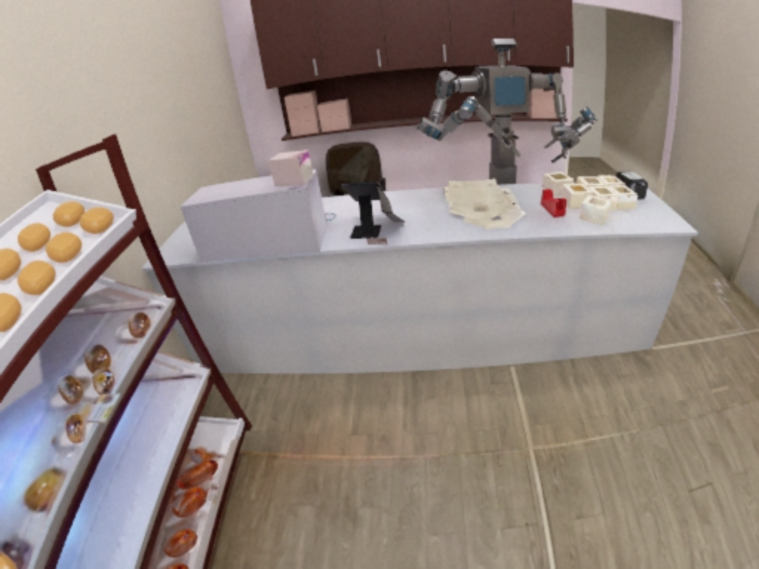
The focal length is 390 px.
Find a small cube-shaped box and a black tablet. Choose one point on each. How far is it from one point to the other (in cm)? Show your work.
Small cube-shaped box: at (294, 162), depth ≈ 155.3 cm
Black tablet: at (366, 188), depth ≈ 174.3 cm
Difference in the image plane ≈ 30.8 cm
Depth difference = 174.3 − 155.3 = 19.0 cm
Total distance = √(difference in the image plane² + depth difference²) = √(30.8² + 19.0²) = 36.2 cm
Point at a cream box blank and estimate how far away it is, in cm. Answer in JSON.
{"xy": [482, 194], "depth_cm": 202.0}
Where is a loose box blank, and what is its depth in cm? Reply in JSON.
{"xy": [510, 215], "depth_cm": 181.7}
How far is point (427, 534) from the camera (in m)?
1.437
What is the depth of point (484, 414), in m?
1.919
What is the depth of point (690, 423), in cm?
157.4
